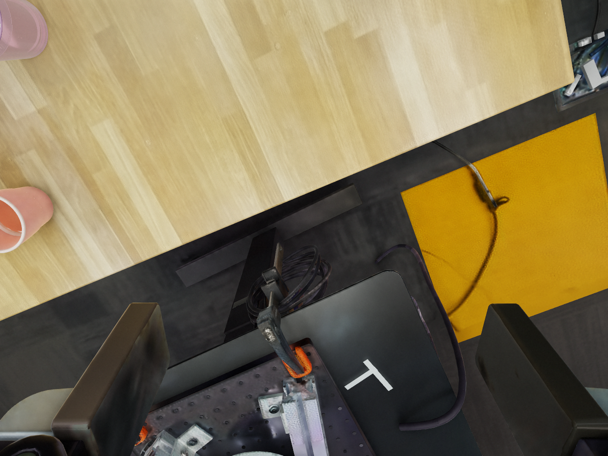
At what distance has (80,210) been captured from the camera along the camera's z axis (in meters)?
0.455

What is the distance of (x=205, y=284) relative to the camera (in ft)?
4.222

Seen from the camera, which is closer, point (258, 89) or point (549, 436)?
point (549, 436)

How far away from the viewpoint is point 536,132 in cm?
115.5

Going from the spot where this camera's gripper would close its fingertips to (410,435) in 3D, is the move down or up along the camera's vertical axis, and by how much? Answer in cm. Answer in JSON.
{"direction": "down", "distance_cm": 28.2}

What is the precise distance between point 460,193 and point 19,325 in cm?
150.4

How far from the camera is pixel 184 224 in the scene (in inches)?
18.25

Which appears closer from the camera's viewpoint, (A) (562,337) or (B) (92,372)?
(B) (92,372)

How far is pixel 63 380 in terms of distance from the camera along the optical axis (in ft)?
4.579

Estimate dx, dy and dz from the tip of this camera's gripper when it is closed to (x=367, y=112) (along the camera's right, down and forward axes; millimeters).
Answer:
(64, -150, 308)

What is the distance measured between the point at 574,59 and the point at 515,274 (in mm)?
661

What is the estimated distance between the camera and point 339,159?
0.444 metres

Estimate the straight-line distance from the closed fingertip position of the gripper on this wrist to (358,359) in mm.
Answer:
447

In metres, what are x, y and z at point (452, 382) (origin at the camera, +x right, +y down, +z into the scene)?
(0.549, 0.570, 1.447)

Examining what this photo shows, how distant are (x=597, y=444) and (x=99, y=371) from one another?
3.73 inches

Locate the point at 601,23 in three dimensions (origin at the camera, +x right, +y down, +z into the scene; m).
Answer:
(0.805, -0.553, 1.064)

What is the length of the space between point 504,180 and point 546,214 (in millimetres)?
189

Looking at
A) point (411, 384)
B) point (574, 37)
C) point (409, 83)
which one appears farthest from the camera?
point (574, 37)

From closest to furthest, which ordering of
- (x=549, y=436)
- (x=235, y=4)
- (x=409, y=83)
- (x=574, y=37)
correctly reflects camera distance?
(x=549, y=436) → (x=235, y=4) → (x=409, y=83) → (x=574, y=37)

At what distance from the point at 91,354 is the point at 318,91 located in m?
1.341

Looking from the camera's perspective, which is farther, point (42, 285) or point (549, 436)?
point (42, 285)

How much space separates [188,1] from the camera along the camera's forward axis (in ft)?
1.272

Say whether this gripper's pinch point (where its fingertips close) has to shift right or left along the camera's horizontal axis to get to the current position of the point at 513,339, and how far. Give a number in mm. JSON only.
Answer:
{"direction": "right", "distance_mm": 43}

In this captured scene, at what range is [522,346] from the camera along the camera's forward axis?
0.287 ft

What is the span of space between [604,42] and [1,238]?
4.641 ft

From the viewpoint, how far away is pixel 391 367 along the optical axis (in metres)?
0.539

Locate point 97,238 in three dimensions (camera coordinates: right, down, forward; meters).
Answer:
(-0.245, 0.013, 0.466)
